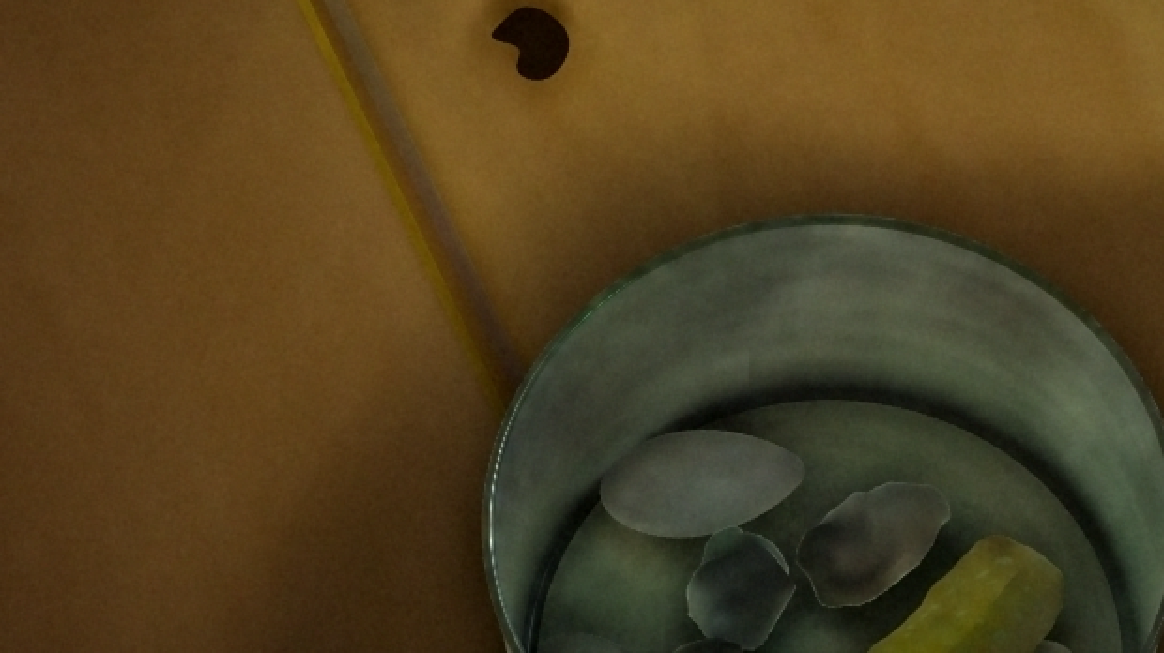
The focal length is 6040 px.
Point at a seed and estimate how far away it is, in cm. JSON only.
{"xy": [695, 479], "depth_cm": 55.6}
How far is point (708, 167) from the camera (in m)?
0.58
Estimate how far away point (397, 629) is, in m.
0.56
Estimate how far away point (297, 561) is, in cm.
55.9
